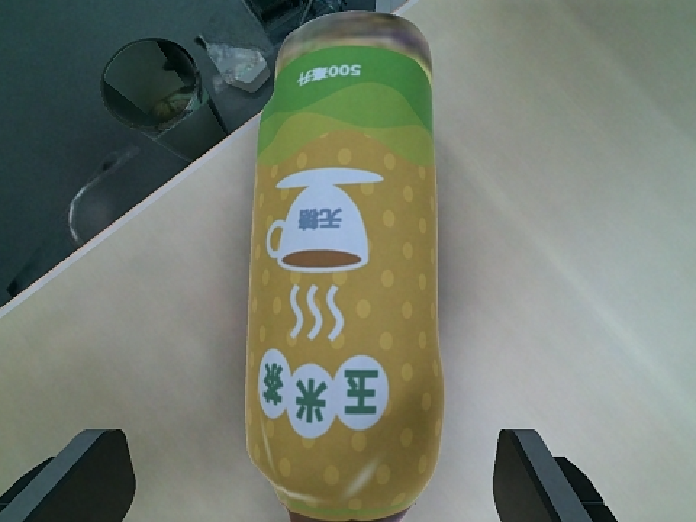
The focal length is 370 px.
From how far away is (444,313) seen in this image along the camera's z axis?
0.545ft

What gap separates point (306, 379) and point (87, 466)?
50mm

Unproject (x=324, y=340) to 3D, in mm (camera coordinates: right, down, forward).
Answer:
(-6, 22, 106)

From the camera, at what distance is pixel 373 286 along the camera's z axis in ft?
0.353

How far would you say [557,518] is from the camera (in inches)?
2.37

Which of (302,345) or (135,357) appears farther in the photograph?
(135,357)

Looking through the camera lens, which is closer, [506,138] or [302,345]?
[302,345]

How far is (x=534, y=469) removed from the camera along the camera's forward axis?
7.0 cm

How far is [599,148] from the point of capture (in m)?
0.173

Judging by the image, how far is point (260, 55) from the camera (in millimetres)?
883

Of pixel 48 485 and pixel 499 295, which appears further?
pixel 499 295

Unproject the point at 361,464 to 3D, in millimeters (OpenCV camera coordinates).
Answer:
(4, 55, 101)

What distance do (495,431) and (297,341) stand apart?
0.106 m

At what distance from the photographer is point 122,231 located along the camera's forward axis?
6.93 inches

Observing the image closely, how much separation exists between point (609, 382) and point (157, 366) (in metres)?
0.200

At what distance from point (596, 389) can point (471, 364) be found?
5.6cm

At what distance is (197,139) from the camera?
0.779 metres
